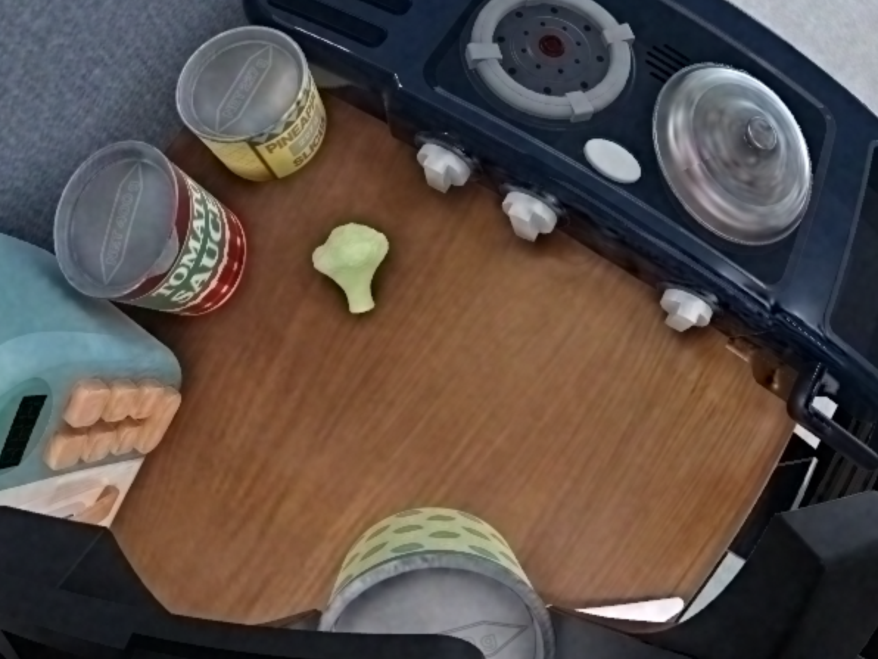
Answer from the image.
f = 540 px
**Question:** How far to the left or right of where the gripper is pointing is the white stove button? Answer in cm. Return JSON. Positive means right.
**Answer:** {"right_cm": 7.8}

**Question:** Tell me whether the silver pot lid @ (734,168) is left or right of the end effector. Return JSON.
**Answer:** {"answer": "right"}

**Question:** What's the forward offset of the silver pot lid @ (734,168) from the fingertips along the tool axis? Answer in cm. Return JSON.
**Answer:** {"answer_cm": 10.8}

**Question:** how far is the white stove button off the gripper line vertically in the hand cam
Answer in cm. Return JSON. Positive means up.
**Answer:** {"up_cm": 13.0}

